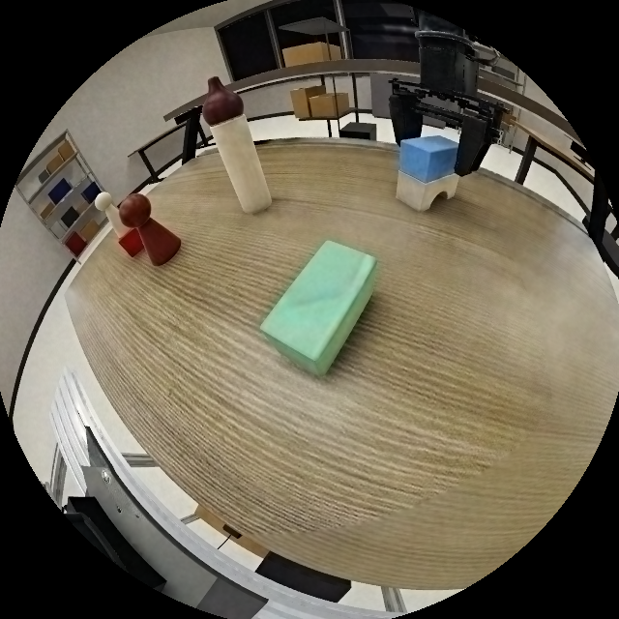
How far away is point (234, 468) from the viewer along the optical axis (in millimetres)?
87

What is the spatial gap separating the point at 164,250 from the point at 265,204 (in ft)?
0.339

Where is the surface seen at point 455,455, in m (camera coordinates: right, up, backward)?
(0.070, -0.070, -0.074)

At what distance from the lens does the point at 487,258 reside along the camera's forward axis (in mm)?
126

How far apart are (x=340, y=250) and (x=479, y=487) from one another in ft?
0.474

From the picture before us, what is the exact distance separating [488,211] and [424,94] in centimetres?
13.0

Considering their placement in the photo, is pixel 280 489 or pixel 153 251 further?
pixel 153 251

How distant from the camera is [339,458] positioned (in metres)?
0.085

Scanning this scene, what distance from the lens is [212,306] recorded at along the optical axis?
0.140 m

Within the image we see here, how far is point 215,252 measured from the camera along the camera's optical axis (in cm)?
16.8

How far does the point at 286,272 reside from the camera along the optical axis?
0.472 ft

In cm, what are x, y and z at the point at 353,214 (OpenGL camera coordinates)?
(3.6, 7.8, -16.6)

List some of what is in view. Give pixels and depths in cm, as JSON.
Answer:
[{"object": "plain wooden arch block", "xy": [447, 186], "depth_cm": 14.9}, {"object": "green block", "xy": [344, 293], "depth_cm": 9.3}, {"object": "blue block", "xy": [427, 154], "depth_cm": 11.2}, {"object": "plain wooden cylinder", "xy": [237, 130], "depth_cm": 12.0}]

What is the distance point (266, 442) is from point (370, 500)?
5.8 cm

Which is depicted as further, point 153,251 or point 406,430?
point 153,251

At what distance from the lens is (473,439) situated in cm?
7.5

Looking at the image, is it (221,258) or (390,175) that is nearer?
(221,258)

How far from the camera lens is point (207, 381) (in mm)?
113
